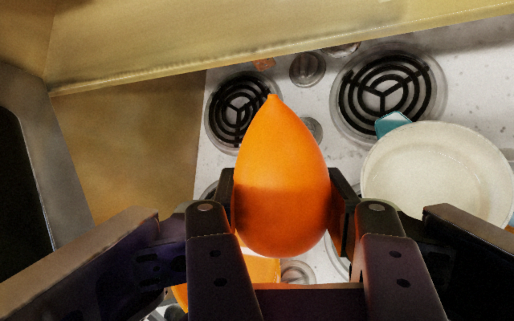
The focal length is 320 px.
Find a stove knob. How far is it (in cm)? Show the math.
Pixel: (305, 72)
Opposite edges: (296, 76), (315, 57)
Span in the image = √((315 - 296)² + (76 - 57)²) = 27 px
Physical span ≈ 3.6 cm
Depth = focal length · physical span / span in the image = 320 · 3.6 / 27 = 42.7 cm
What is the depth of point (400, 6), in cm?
15.4
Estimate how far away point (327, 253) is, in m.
0.382
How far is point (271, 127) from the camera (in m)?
0.110
